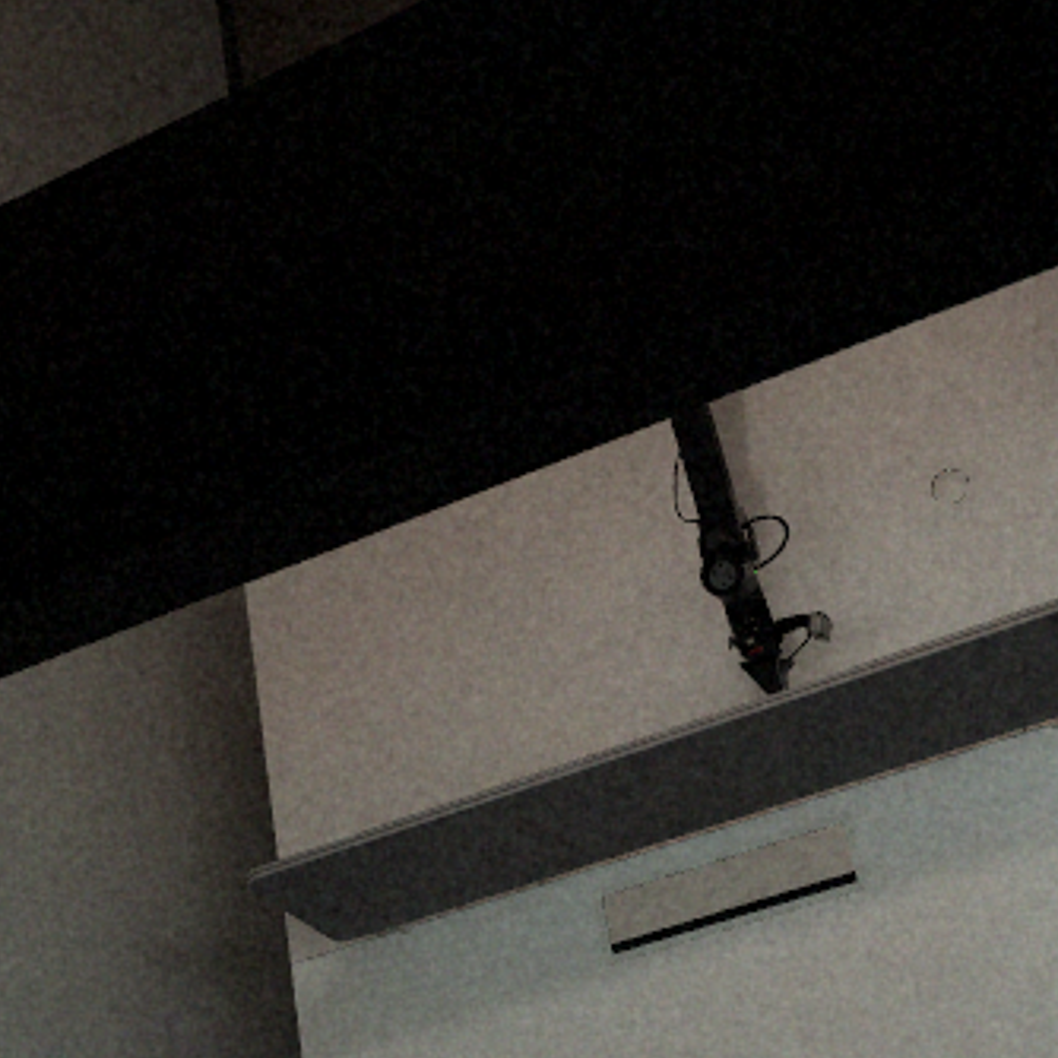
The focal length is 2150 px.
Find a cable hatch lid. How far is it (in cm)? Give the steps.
Position in the image: (752, 879)
Edges: (608, 920), (848, 846)
Apparent size = sqrt((848 - 608)^2 + (920 - 846)^2) = 251 px
True size ≈ 36.4 cm
Distance = focal length * true size / apparent size = 2150 * 36.4 / 251 = 311.8 cm
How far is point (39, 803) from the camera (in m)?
3.257
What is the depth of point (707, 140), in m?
1.059
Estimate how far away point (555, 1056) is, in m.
3.109
